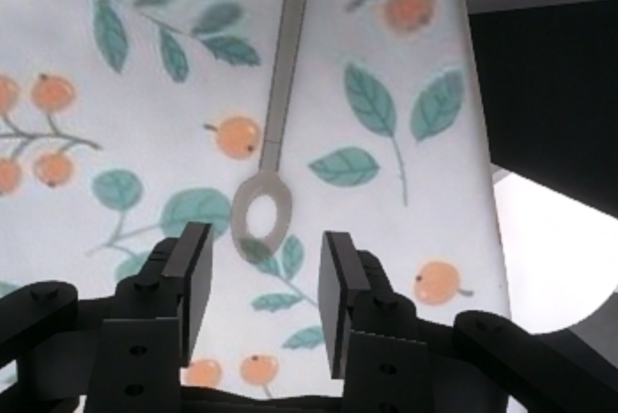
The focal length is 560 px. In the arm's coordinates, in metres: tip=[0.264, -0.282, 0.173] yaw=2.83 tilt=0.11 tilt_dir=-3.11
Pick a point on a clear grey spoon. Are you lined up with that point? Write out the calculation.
Clear grey spoon: pixel (270, 172)
Where the gripper would land: (245, 171)
Error right in the image ≈ 0.011 m
Error up in the image ≈ 0.001 m
Image right, in the arm's axes = (cos(yaw), sin(yaw)) = (cos(2.83), sin(2.83)) = (-0.952, 0.307)
Image up, in the arm's axes = (-sin(yaw), cos(yaw)) = (-0.307, -0.952)
Move = error right × image right + error up × image up = 0.011 × (-0.952, 0.307) + 0.001 × (-0.307, -0.952) = (-0.011, 0.002) m
Target = tip + move = (0.264, -0.282) + (-0.011, 0.002) = (0.253, -0.280) m
Length of the move = √((-0.011)² + 0.002²) = 0.011 m
Lined up (within 0.02 m)? 0.011 < 0.02, so yes
